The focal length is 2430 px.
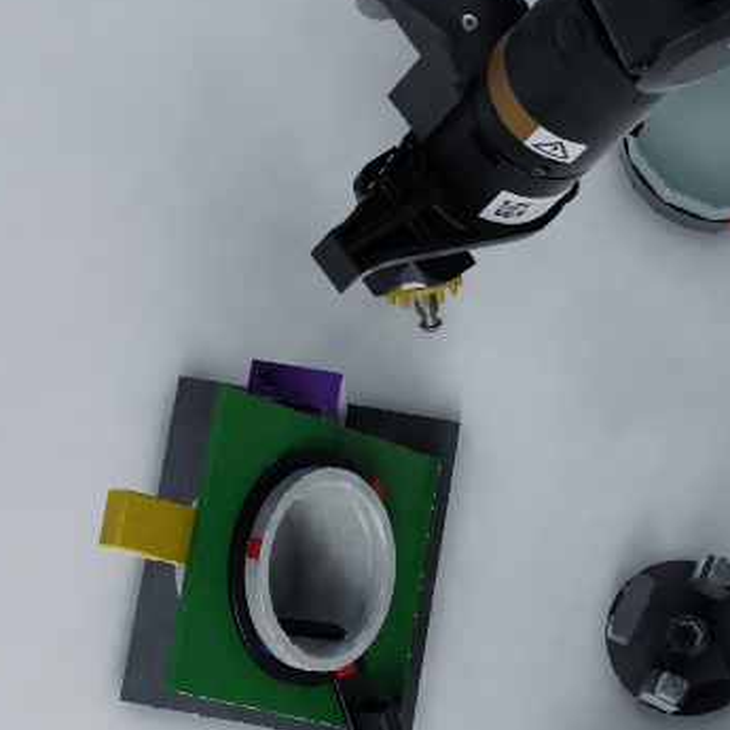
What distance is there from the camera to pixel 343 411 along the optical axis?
1.03 metres

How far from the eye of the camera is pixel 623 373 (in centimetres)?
107.4

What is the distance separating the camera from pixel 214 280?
1.08 m

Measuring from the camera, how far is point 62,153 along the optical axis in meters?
1.09

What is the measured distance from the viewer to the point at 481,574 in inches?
41.71

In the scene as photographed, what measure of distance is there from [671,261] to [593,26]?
0.888ft

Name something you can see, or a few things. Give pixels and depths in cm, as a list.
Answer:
- stand (229, 445): 93.1 cm
- case (316, 576): 100.6 cm

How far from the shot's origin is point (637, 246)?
1.08 m

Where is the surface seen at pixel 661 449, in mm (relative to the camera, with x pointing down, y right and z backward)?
(36, 128, -1068)

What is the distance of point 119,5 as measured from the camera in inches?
43.61

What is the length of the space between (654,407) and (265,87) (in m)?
0.23

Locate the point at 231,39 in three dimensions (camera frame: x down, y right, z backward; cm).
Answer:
(-14.9, -6.1, -110.4)

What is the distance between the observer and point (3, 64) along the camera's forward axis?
110.3cm
